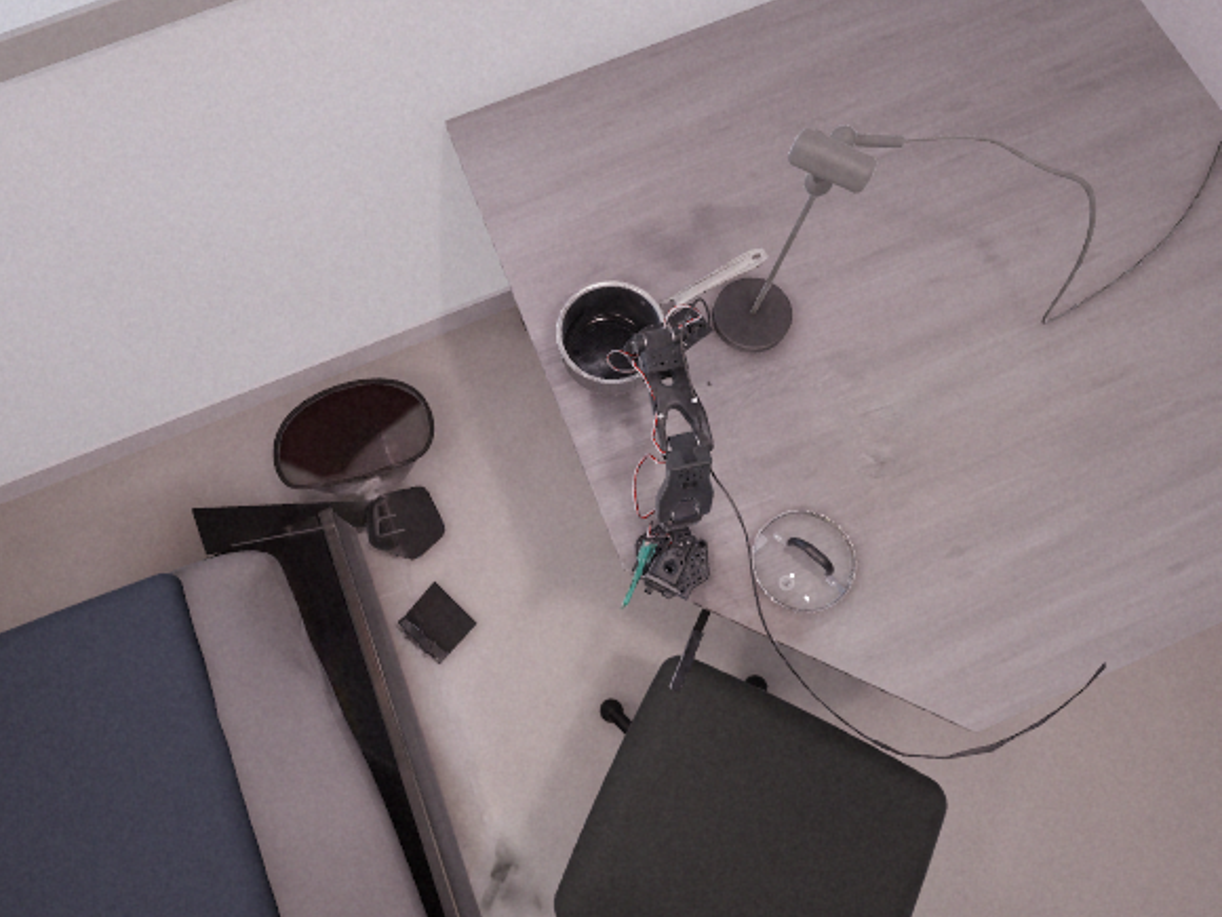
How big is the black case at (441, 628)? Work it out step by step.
True size ≈ 14.1 cm
Endpoints: (415, 604), (459, 644)
Size in the image = sqrt((459 - 415)^2 + (644 - 604)^2) = 59 px
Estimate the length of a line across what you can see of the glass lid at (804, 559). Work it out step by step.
True size ≈ 14.4 cm
Endpoints: (804, 510), (804, 612)
Size in the image = 612 - 510 = 102 px
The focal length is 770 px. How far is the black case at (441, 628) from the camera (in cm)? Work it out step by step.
Distance from the camera = focal length * true size / size in the image = 770 * 14.1 / 59 = 184.0 cm
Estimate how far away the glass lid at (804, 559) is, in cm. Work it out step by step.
Distance from the camera = focal length * true size / size in the image = 770 * 14.4 / 102 = 108.7 cm
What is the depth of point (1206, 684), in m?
1.731
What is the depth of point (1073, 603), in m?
1.063
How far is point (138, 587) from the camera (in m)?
1.478
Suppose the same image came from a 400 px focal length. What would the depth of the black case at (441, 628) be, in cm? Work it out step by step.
Distance from the camera = focal length * true size / size in the image = 400 * 14.1 / 59 = 95.6 cm
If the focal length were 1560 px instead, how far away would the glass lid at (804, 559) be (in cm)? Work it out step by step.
Distance from the camera = focal length * true size / size in the image = 1560 * 14.4 / 102 = 220.2 cm
